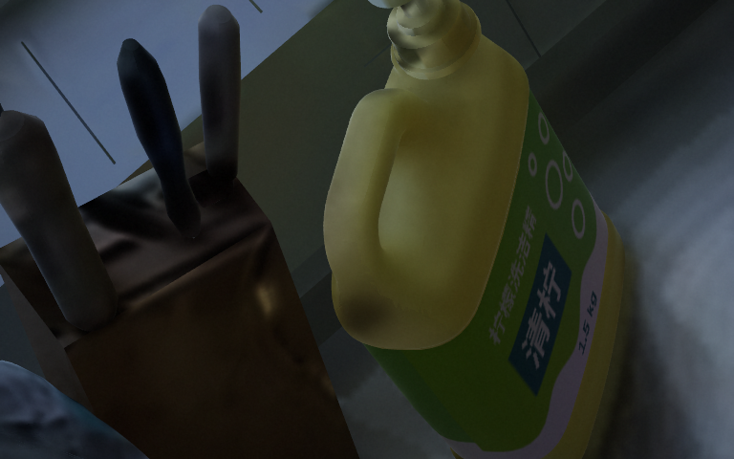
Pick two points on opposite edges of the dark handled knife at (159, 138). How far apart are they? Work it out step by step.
Real size: about 1.8 cm
Edge pixels: (141, 144), (180, 132)
Size in the image = sqrt((180 - 141)^2 + (144 - 132)^2) = 41 px
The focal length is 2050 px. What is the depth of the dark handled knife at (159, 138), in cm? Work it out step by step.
Depth = focal length * real size / size in the image = 2050 * 1.8 / 41 = 90.0 cm
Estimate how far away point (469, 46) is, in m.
0.881
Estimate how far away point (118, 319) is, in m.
0.874
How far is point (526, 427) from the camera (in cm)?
93.6
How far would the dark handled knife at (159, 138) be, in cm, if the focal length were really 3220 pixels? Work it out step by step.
Depth = focal length * real size / size in the image = 3220 * 1.8 / 41 = 141.4 cm
